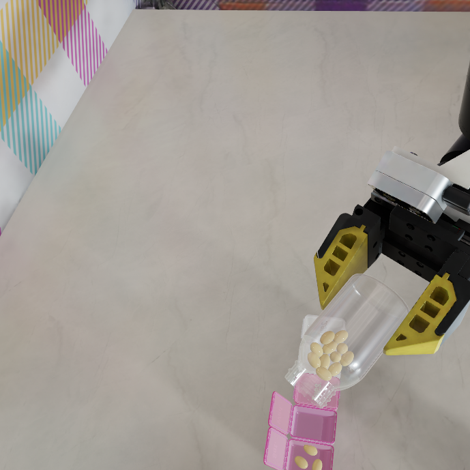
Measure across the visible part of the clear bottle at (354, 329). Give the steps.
Physical span ≈ 9.3 cm
Endpoints: (301, 394), (390, 287)
Span in pixels = sqrt((390 - 301)^2 + (394 - 287)^2) = 139 px
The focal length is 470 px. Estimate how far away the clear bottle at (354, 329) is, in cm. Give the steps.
Depth = focal length * physical span / span in pixels = 470 * 9.3 / 139 = 31.4 cm
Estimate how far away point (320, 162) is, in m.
0.58
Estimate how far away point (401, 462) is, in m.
0.40
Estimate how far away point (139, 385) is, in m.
0.47
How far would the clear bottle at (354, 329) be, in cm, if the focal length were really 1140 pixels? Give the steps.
Depth = focal length * physical span / span in pixels = 1140 * 9.3 / 139 = 76.3 cm
